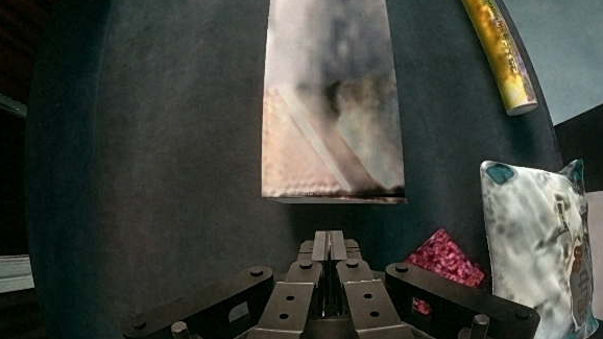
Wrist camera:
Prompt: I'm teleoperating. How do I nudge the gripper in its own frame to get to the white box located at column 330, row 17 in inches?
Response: 0 inches to the right, then 6 inches up, then 3 inches forward

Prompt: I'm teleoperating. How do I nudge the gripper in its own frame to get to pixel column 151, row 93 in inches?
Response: 8 inches to the left, then 4 inches up, then 7 inches forward

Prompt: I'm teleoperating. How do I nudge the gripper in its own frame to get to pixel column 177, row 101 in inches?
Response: 6 inches to the left, then 4 inches up, then 6 inches forward

